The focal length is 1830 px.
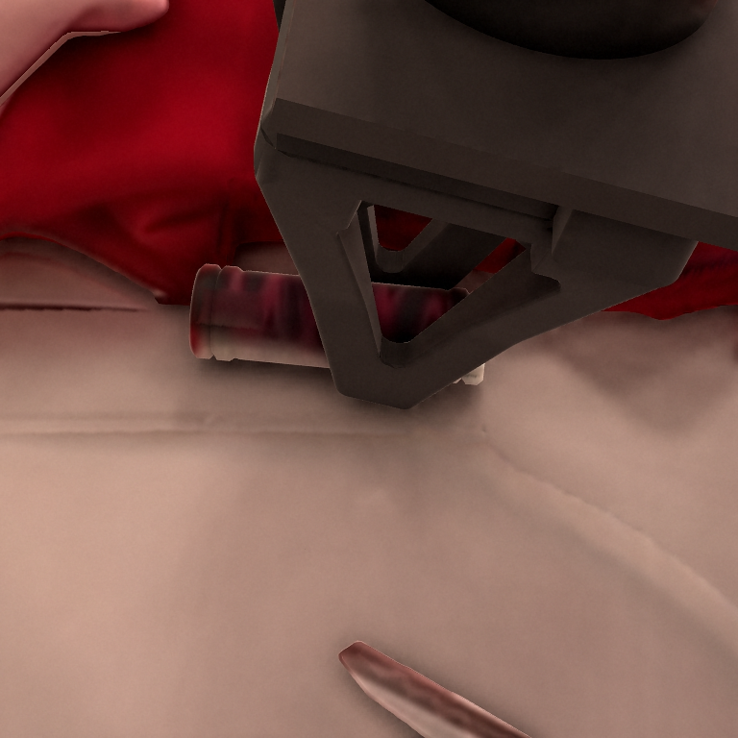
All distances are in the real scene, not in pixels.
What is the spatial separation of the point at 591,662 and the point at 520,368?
0.065 metres

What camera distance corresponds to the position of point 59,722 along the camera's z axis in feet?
0.965

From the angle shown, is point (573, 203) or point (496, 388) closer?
point (573, 203)

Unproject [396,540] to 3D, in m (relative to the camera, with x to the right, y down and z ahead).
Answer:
(0.005, 0.030, 0.320)

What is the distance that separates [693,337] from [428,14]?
12.5 cm

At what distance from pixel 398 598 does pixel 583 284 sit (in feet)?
0.215

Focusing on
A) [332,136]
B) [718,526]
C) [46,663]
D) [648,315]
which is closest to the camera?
[332,136]

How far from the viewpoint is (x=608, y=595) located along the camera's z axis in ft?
1.029

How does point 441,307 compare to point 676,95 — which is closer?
point 676,95

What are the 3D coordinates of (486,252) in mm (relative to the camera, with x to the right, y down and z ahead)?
(21, -21, 333)

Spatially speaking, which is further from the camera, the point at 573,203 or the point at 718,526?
the point at 718,526

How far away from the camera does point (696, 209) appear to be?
23.9 cm

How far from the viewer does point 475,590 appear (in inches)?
12.34

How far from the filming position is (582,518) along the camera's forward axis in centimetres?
32.4

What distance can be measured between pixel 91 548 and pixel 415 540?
0.185ft

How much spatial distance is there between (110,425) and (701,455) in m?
0.108

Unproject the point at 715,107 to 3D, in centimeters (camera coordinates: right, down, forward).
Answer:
(4.8, -3.6, 25.2)

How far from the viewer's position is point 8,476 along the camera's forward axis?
327mm

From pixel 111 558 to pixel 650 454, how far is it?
9.9 cm

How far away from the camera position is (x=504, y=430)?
33.7 cm

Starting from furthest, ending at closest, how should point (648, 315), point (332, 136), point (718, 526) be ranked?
point (648, 315) > point (718, 526) > point (332, 136)

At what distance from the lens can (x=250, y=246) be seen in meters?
0.367

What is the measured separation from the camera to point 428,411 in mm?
339
